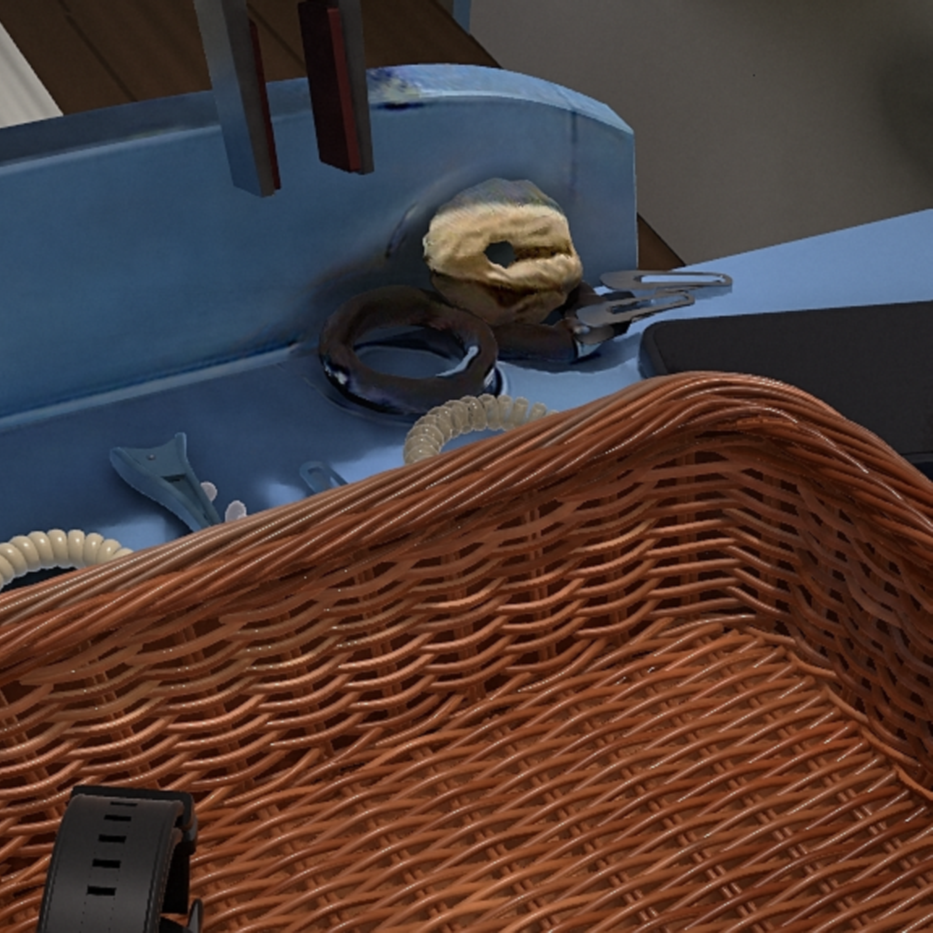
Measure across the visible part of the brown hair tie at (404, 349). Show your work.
Physical size ≈ 5.3 cm
Endpoints: (319, 349), (498, 349)
Apparent size = 498 − 319 = 179 px
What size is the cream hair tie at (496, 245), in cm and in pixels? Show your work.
Physical size ≈ 4.7 cm
Endpoints: (476, 184), (523, 325)
Apparent size = √((523 − 476)² + (325 − 184)²) = 149 px
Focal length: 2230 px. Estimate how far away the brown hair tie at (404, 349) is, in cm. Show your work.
Depth = focal length × physical size ÷ apparent size = 2230 × 5.3 ÷ 179 = 66.0 cm
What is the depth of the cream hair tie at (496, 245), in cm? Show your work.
Depth = focal length × physical size ÷ apparent size = 2230 × 4.7 ÷ 149 = 70.3 cm
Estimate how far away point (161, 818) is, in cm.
44.6
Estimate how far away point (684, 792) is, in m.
0.530
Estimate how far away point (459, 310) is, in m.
0.676
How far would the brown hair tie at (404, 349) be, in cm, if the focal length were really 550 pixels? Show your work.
Depth = focal length × physical size ÷ apparent size = 550 × 5.3 ÷ 179 = 16.3 cm
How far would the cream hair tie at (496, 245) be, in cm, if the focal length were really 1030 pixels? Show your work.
Depth = focal length × physical size ÷ apparent size = 1030 × 4.7 ÷ 149 = 32.5 cm
